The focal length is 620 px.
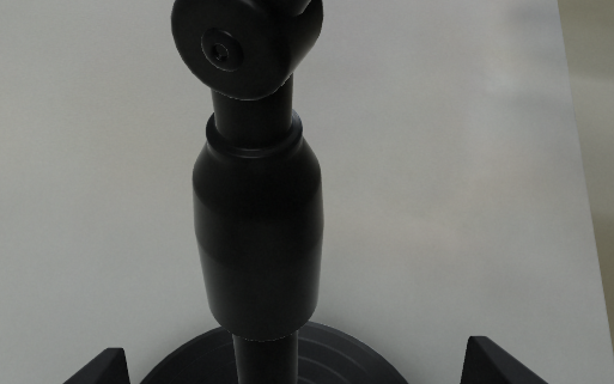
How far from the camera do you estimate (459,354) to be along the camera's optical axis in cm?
24.5

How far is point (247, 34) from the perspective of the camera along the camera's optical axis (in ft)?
0.246

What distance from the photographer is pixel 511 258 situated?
278mm

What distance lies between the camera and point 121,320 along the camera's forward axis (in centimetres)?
25.2

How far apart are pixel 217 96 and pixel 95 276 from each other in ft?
0.663

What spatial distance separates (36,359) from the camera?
0.238 m

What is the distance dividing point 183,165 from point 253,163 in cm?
23.0

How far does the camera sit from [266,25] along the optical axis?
2.90 inches

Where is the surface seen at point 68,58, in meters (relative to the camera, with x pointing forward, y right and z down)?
(0.377, -0.146, -0.082)

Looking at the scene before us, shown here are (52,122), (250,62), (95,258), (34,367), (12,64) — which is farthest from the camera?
(12,64)

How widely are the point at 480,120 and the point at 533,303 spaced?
11.8cm

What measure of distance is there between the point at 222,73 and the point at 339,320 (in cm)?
18.7

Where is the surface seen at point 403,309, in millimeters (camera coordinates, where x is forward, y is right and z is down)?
(259, 40, 48)

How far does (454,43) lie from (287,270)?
0.322 m

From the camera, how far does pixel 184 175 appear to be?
31.0cm

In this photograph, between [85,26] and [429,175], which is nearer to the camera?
[429,175]

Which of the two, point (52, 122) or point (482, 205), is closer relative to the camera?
point (482, 205)

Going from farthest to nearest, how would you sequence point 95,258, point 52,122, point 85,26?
1. point 85,26
2. point 52,122
3. point 95,258

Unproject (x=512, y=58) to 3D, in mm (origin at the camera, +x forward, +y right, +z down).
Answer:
(384, 125, -82)

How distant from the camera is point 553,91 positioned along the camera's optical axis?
0.362 m

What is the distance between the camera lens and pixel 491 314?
0.847ft

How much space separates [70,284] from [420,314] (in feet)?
0.488
